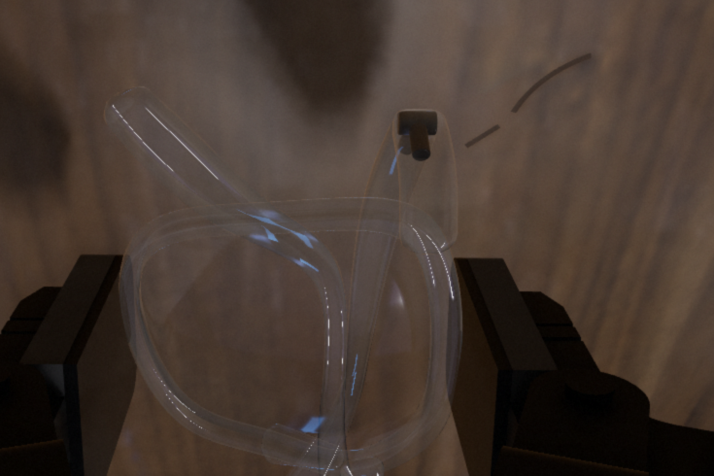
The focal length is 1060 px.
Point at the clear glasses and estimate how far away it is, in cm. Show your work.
Pixel: (357, 284)
Edges: (119, 281), (458, 281)
Apparent size = 458 - 119 = 339 px
True size ≈ 4.5 cm
Distance from the camera = focal length · true size / apparent size = 1060 · 4.5 / 339 = 14.1 cm
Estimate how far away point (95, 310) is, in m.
0.132
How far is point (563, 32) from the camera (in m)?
0.171
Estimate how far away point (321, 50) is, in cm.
16.3
